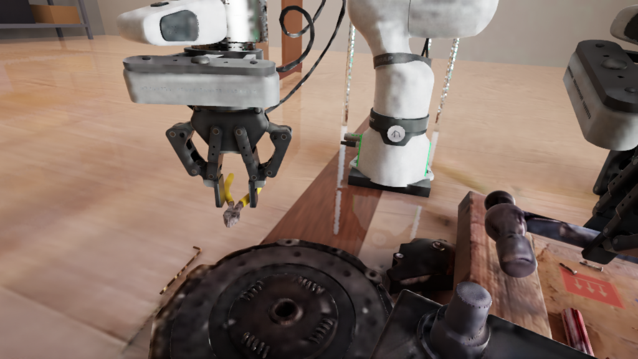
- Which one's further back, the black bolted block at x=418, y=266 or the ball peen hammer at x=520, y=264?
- the black bolted block
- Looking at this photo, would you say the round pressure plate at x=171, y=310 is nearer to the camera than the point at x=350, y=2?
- yep
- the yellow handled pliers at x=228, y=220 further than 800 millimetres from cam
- nope
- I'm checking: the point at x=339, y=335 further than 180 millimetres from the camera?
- yep
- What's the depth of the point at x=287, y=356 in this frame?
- 288 millimetres
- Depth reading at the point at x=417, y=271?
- 415 millimetres
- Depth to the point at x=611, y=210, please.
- 301 millimetres
